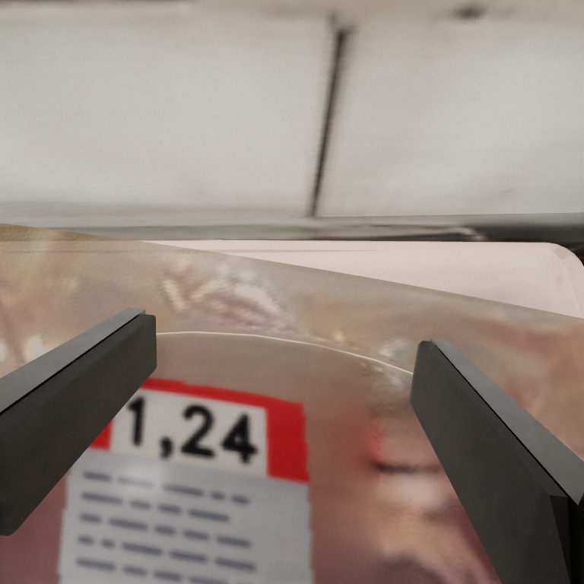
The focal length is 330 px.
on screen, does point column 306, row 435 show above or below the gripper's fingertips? Below
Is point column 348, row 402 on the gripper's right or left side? Right
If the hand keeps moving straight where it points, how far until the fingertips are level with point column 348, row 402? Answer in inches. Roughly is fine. Approximately 1 inch
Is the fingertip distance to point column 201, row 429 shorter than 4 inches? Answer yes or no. Yes
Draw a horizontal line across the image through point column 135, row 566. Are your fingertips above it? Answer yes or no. Yes
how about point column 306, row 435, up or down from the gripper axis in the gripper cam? Down
